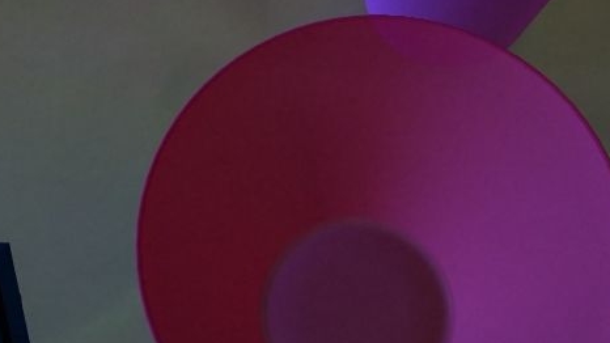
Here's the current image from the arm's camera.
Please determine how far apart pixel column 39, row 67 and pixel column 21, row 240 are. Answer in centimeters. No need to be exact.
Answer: 6
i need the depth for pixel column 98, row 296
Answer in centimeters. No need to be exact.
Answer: 18
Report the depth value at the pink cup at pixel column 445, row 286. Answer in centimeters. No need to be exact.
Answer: 18
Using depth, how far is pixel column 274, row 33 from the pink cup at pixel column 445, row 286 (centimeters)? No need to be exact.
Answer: 10
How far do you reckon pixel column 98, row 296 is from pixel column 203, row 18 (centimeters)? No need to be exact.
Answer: 9
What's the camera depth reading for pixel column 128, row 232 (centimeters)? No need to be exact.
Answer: 19
